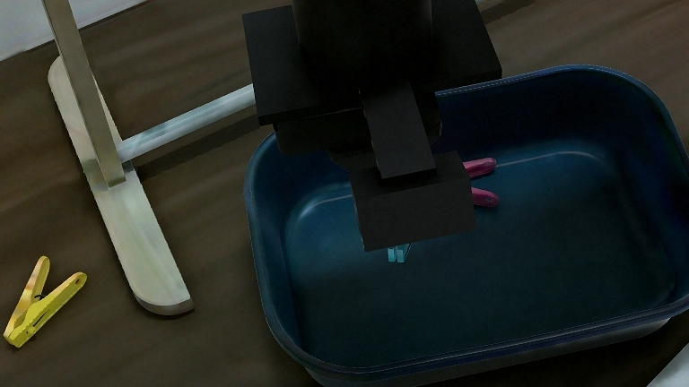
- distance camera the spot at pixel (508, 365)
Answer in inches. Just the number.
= 20.9
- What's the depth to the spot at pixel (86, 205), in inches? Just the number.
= 24.6
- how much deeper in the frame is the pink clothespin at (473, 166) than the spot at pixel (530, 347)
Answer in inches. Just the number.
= 4.6
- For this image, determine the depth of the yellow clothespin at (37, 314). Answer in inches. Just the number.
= 22.3
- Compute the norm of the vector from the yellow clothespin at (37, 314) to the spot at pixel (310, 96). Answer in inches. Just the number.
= 10.1
